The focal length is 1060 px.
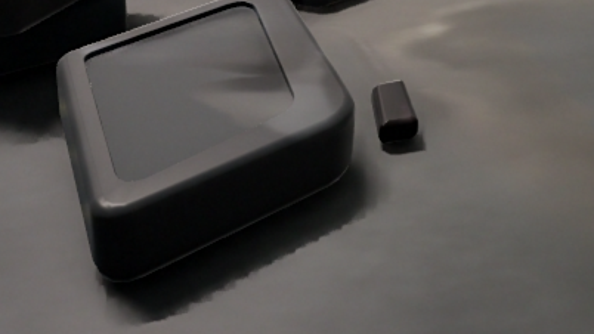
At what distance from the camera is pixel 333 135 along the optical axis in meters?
0.230

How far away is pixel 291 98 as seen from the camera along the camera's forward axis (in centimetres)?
24.2

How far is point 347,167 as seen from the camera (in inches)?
9.75

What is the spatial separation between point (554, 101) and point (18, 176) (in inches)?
5.53

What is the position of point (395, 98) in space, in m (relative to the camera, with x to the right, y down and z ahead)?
(0.025, -0.017, 0.266)

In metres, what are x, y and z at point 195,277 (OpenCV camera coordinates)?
(-0.020, 0.022, 0.207)

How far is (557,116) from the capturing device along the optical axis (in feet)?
0.903

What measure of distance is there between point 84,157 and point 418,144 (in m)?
0.086

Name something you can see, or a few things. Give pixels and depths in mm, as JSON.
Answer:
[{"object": "tiny dark block", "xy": [399, 111], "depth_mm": 260}, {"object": "grey rounded slab", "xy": [186, 126], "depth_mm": 228}]

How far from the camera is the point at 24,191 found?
0.769 ft

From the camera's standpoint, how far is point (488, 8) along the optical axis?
34.5 centimetres

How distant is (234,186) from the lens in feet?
0.697

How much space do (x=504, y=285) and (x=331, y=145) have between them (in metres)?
0.050

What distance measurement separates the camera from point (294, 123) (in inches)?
8.96
